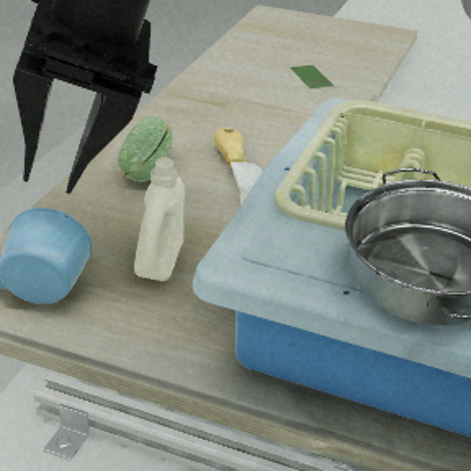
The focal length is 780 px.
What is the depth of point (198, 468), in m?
0.442
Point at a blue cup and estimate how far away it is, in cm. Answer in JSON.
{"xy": [41, 236], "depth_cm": 51.7}
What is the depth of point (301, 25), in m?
1.052
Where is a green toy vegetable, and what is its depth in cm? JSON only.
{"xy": [151, 136], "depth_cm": 67.4}
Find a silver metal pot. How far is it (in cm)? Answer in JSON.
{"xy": [440, 241], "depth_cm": 45.9}
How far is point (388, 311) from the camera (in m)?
0.411
